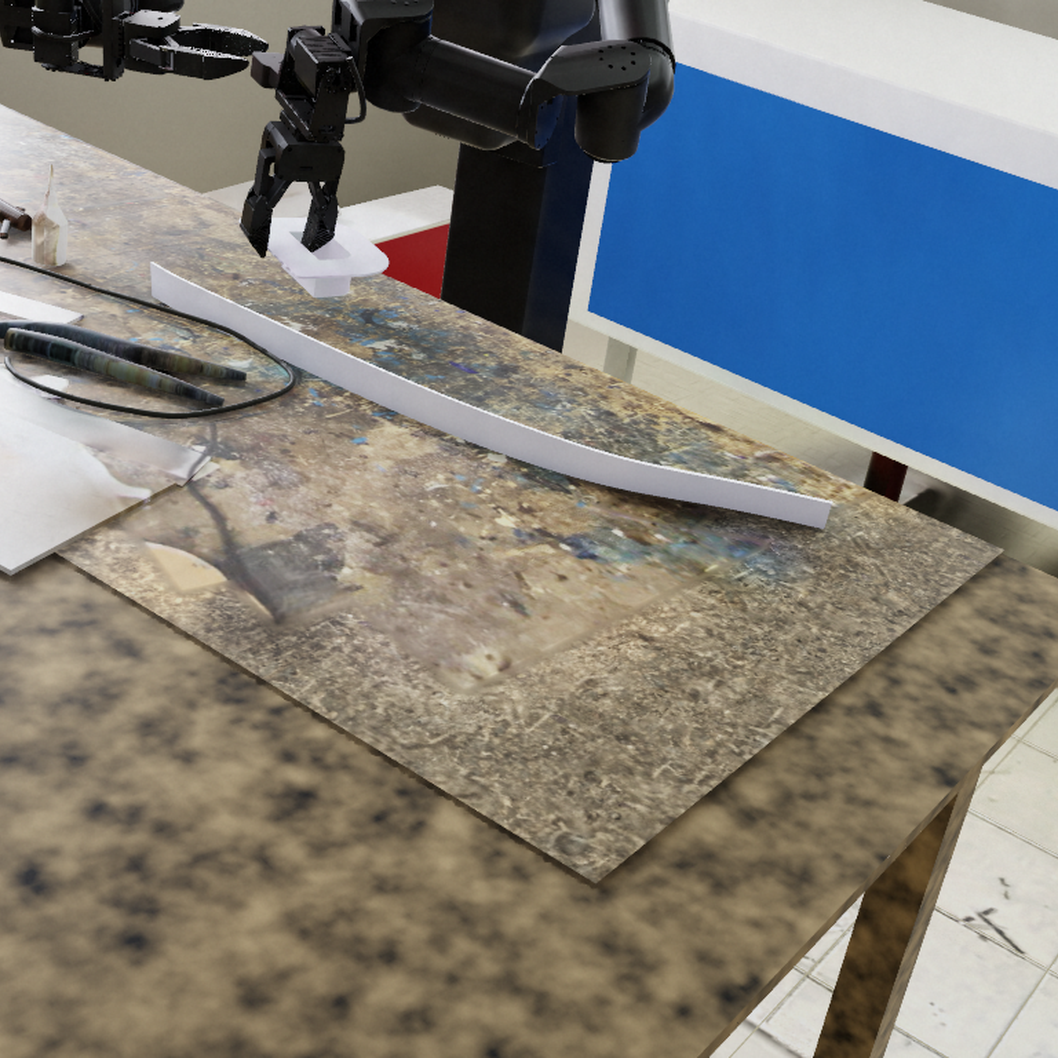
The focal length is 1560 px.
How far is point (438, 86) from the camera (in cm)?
175.8
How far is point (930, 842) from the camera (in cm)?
155.5
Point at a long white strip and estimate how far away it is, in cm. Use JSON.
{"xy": [670, 485], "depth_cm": 164.5}
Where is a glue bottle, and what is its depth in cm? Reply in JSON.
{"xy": [46, 255], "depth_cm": 187.7}
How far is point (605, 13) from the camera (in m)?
1.878
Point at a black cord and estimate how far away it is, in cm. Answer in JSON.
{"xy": [121, 408], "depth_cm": 158.1}
